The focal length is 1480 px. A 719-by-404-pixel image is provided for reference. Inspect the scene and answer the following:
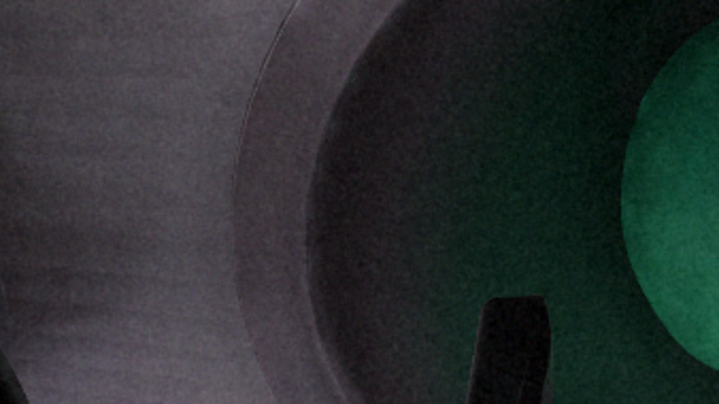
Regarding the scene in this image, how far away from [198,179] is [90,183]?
0.016 metres

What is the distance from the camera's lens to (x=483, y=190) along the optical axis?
10.71 inches

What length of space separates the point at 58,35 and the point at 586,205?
0.113 m

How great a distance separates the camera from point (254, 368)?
0.241 m

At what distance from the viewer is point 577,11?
10.39 inches

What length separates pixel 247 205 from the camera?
8.66 inches

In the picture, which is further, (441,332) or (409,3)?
(441,332)

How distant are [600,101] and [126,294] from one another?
0.319ft

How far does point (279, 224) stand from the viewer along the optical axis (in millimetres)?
221

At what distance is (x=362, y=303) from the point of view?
0.248 meters

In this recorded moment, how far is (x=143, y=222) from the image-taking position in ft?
0.745

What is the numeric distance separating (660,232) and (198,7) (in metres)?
0.081

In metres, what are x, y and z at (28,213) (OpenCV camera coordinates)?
(-0.049, 0.002, 0.229)

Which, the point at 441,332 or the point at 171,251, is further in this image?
the point at 441,332

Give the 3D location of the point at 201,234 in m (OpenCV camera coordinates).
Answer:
(-0.024, 0.005, 0.227)

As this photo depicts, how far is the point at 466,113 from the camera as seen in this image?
26.4cm

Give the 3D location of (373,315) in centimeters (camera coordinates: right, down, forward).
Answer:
(0.2, 1.9, 25.1)

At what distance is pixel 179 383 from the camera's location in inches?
9.62
